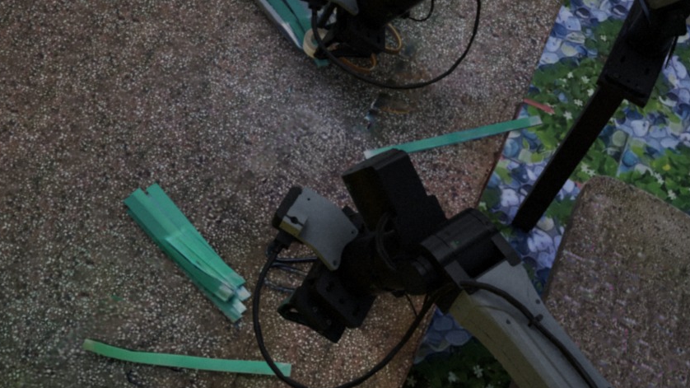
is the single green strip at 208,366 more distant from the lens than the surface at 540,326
Yes.
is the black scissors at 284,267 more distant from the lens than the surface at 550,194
No.
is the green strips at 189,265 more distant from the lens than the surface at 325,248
Yes.
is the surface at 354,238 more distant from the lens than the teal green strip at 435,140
No.
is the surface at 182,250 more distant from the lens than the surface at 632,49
No.
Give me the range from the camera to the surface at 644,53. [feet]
5
